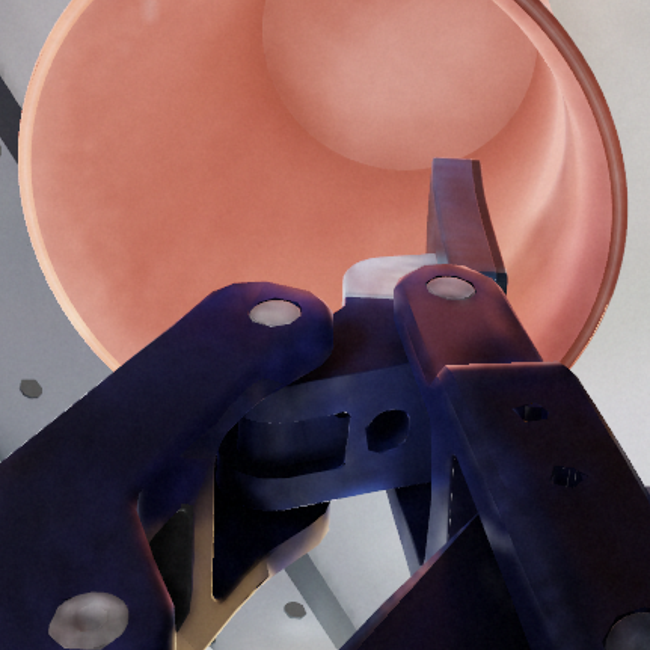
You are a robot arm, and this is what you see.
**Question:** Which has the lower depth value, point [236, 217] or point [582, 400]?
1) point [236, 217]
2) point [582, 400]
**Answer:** 2

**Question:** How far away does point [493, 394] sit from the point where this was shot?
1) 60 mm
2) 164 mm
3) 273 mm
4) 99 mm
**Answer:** 4

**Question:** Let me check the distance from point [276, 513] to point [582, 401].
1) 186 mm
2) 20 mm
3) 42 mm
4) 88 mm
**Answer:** 3

